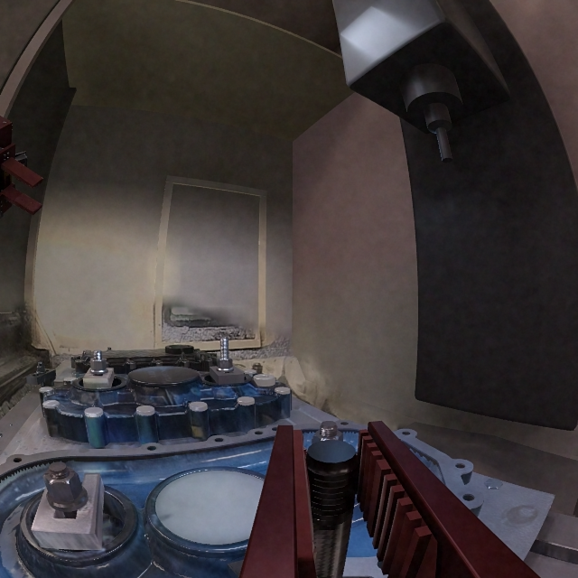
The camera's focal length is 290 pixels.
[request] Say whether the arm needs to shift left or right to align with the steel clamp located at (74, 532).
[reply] Compared with the jaws, the steel clamp located at (74, 532) is off to the left.
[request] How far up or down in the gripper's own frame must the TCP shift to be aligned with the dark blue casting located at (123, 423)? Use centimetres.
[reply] The TCP, moving up or down in the gripper's frame to center on the dark blue casting located at (123, 423), needs to go 11.5 cm down.
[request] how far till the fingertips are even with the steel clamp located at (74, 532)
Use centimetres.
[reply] The forward offset of the steel clamp located at (74, 532) from the gripper's fingertips along the tool axis is 2.6 cm.
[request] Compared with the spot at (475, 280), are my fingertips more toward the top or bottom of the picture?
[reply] The fingertips are closer to the bottom edge than the spot at (475, 280).
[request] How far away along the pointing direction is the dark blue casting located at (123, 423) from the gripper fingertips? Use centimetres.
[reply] Measured along the approach axis, the fingertips are short of the dark blue casting located at (123, 423) by 24.1 cm.
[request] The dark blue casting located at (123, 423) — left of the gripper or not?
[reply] Yep.
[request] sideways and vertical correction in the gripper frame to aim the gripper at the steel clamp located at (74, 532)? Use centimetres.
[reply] The in-plane displacement from the gripper axis to the steel clamp located at (74, 532) amounts to 13.2 cm left and 9.1 cm down.
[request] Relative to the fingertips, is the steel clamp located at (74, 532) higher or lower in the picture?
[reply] In the picture, the steel clamp located at (74, 532) appears lower than the fingertips.
